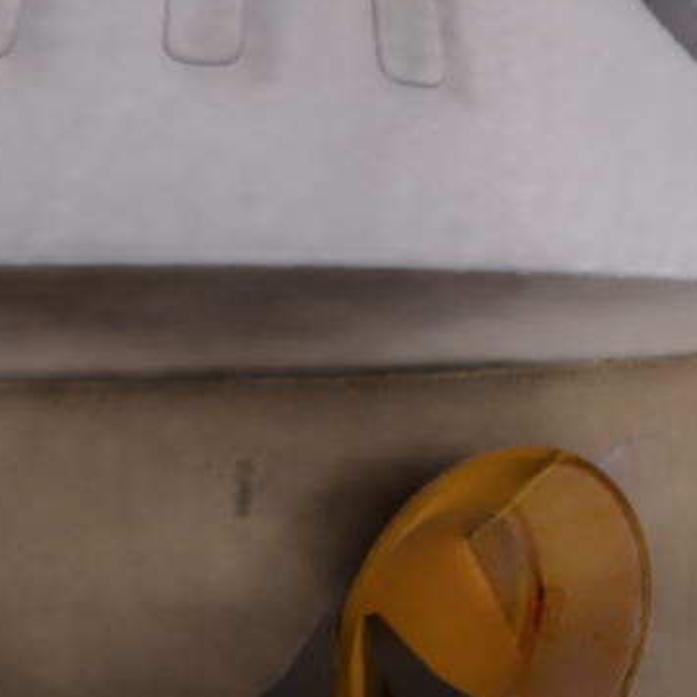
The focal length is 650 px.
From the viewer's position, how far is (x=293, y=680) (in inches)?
2.89

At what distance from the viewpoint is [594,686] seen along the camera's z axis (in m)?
0.13

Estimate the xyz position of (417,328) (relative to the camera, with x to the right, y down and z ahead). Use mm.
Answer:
(9, -3, 86)

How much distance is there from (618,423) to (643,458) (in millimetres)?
15

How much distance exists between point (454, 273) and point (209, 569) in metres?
0.10

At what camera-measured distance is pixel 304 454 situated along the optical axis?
14.6 cm

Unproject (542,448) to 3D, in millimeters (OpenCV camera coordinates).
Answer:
(38, 20, 124)

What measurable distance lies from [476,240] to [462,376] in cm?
11.2

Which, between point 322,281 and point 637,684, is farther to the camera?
point 637,684

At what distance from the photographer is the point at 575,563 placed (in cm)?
14.3

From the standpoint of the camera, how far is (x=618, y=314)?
0.09 m

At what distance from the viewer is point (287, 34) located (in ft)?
0.16

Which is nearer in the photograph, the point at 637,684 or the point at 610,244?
the point at 610,244

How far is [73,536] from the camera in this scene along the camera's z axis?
5.01 inches

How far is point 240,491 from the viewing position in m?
0.14

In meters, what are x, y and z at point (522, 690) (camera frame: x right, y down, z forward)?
(0.043, 0.083, 0.139)

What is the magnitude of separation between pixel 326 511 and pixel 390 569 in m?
0.02

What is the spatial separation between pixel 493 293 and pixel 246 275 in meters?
0.03

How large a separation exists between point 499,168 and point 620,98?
0.02 meters

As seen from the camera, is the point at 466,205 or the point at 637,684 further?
the point at 637,684

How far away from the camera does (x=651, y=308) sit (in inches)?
3.27
